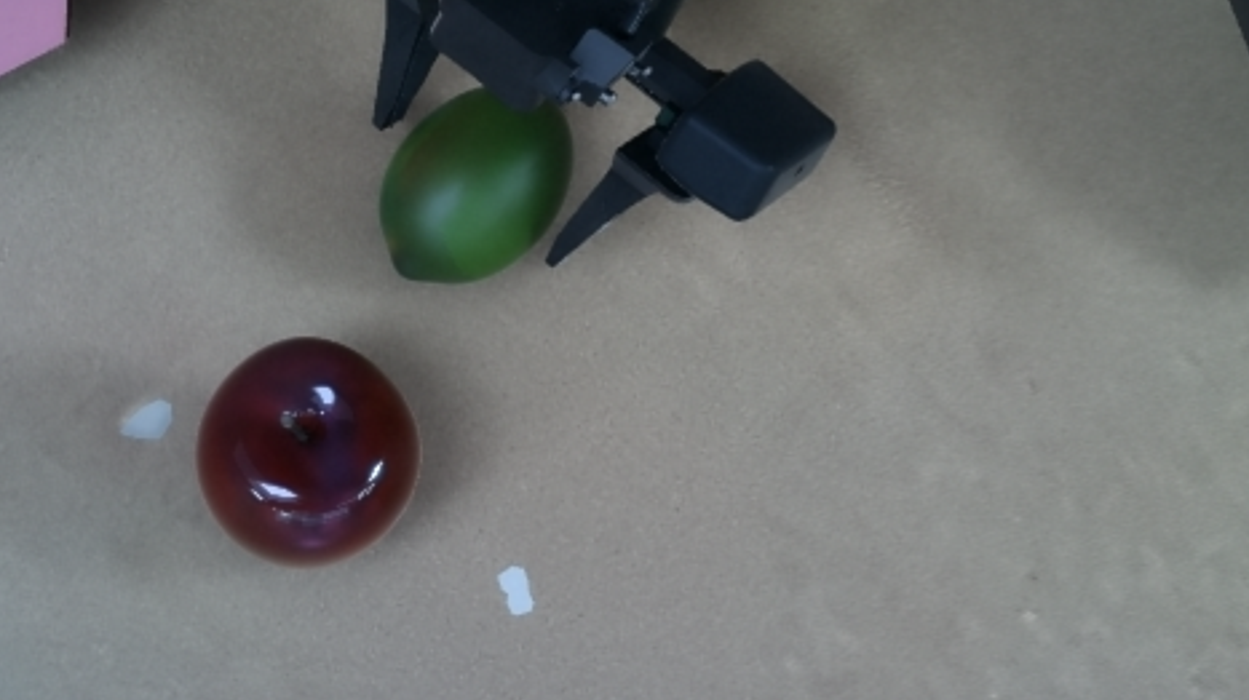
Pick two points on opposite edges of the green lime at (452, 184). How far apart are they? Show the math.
Real span ≈ 6.2 cm
Endpoints: (385, 173), (564, 203)
Span in pixels = √((564 − 385)² + (203 − 173)²) = 181 px
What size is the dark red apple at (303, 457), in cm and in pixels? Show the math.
Real span ≈ 7.5 cm
Endpoints: (227, 534), (387, 374)
Span in pixels = √((387 − 227)² + (534 − 374)²) = 226 px
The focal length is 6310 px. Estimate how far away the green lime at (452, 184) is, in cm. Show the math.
Depth = focal length × real span ÷ span in pixels = 6310 × 6.2 ÷ 181 = 216.1 cm
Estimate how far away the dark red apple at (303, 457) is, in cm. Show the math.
Depth = focal length × real span ÷ span in pixels = 6310 × 7.5 ÷ 226 = 209.4 cm
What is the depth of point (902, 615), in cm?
216.1
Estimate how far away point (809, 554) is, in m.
2.17
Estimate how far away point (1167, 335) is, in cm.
221.1
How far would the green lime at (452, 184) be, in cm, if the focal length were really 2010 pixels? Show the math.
Depth = focal length × real span ÷ span in pixels = 2010 × 6.2 ÷ 181 = 68.9 cm
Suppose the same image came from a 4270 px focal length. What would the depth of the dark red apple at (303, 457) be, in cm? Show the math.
Depth = focal length × real span ÷ span in pixels = 4270 × 7.5 ÷ 226 = 141.7 cm
